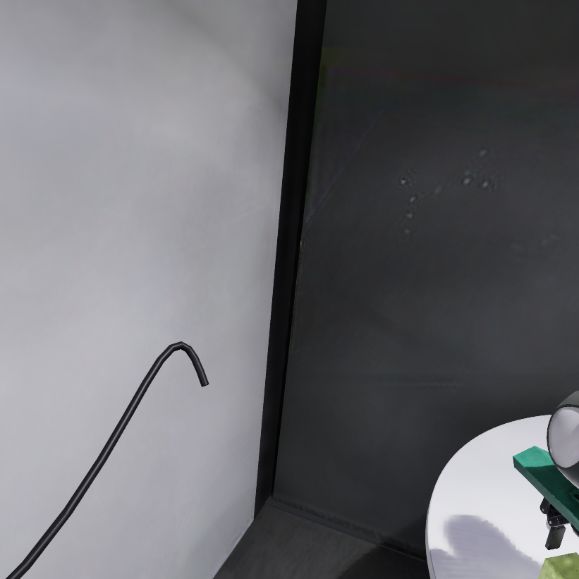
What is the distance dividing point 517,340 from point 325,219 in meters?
0.596

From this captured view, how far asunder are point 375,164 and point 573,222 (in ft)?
1.624

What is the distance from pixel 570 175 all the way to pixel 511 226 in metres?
0.174

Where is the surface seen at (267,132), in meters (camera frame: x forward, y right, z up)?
(1.425, -0.049, 0.358)

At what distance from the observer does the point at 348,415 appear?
6.129 feet

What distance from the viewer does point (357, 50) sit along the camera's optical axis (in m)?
1.519

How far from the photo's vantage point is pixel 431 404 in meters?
1.741

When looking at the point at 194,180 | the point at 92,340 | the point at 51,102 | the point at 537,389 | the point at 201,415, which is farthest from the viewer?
the point at 537,389

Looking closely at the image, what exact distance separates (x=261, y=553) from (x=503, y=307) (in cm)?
104.3

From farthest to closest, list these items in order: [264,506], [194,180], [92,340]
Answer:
[264,506] > [194,180] > [92,340]

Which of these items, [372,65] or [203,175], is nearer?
[203,175]

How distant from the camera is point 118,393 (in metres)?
1.101

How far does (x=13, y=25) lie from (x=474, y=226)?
3.711 ft

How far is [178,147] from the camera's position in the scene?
110.2cm

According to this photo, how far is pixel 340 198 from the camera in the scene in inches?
65.25

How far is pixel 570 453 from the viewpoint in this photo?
609 millimetres

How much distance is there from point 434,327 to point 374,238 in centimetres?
29.0

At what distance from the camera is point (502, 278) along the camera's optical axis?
1549 mm

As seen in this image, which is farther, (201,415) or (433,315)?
(433,315)

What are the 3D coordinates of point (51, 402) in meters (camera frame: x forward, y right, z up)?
(0.940, -0.359, -0.171)

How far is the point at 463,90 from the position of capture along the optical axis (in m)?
1.449

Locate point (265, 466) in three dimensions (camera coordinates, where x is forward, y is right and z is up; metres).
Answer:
(1.999, -0.078, -0.575)

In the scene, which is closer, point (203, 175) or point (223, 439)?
point (203, 175)
